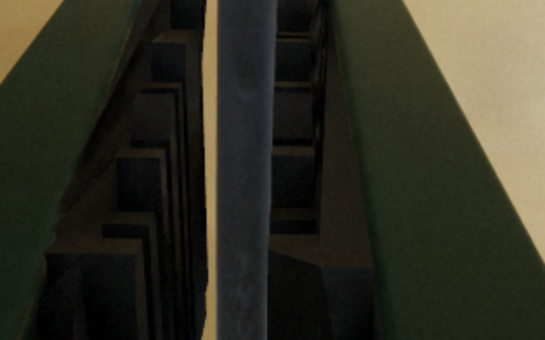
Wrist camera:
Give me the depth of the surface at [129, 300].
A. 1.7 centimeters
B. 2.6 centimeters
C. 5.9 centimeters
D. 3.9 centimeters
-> D
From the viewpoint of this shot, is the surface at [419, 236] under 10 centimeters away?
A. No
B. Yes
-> B
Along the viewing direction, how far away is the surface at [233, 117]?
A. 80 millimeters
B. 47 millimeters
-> A
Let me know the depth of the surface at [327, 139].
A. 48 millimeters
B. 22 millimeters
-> A
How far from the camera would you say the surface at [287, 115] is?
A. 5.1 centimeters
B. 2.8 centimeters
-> A
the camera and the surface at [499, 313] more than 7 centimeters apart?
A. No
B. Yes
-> A
